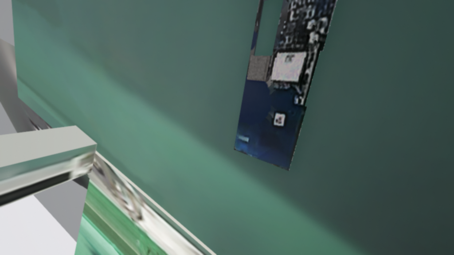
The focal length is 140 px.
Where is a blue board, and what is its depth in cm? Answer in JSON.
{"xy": [277, 89], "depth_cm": 7.9}
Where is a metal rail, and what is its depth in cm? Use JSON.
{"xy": [117, 191], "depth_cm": 15.4}
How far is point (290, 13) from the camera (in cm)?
7.1
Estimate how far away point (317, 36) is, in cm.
6.6
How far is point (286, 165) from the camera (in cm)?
8.2
